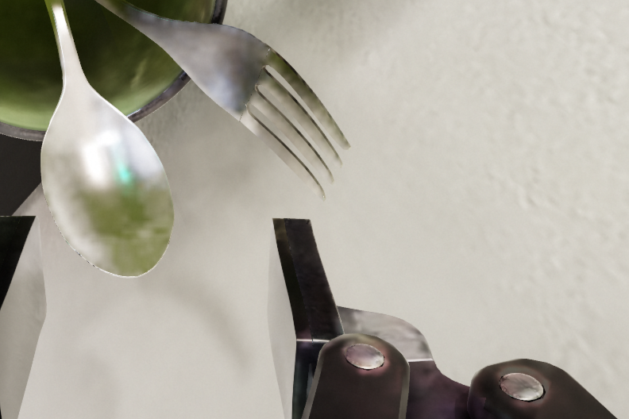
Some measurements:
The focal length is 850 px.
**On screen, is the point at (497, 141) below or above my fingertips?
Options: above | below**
above

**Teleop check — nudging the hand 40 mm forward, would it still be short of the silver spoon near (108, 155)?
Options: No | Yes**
Yes

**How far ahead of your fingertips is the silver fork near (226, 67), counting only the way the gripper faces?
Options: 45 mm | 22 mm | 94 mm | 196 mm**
94 mm

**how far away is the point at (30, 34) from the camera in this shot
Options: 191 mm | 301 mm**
301 mm

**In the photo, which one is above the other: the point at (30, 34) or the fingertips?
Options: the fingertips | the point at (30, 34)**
the point at (30, 34)

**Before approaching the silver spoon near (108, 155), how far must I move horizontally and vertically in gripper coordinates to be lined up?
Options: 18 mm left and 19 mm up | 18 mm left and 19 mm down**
18 mm left and 19 mm down

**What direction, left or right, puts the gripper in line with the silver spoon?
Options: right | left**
left

